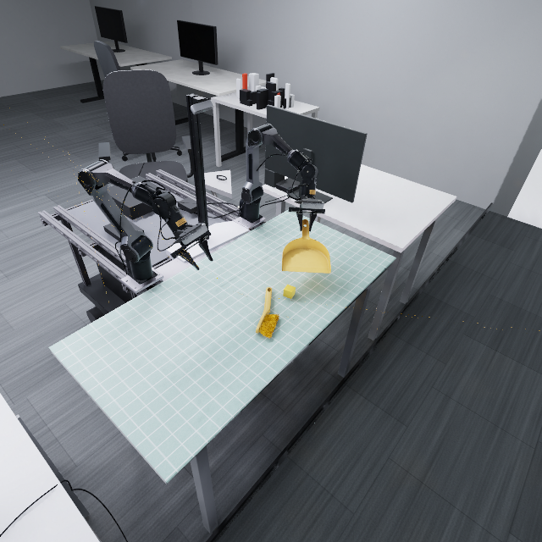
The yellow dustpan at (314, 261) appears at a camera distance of 5ft.
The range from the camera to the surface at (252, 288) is 5ft.
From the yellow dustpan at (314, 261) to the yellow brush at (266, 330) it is 1ft.
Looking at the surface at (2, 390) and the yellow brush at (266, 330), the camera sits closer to the yellow brush at (266, 330).
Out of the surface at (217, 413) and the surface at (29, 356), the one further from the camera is the surface at (29, 356).
